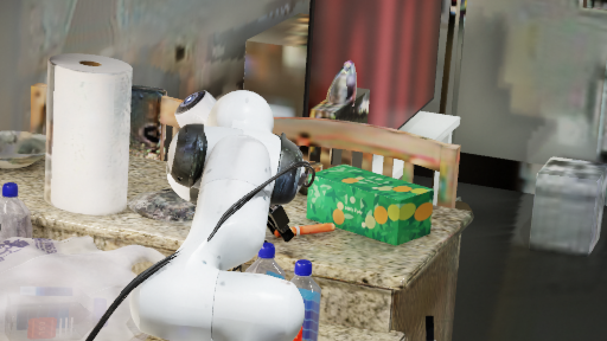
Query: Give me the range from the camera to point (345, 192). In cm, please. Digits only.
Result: 363
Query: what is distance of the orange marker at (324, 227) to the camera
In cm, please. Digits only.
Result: 362
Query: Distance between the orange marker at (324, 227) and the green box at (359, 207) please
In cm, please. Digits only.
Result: 8
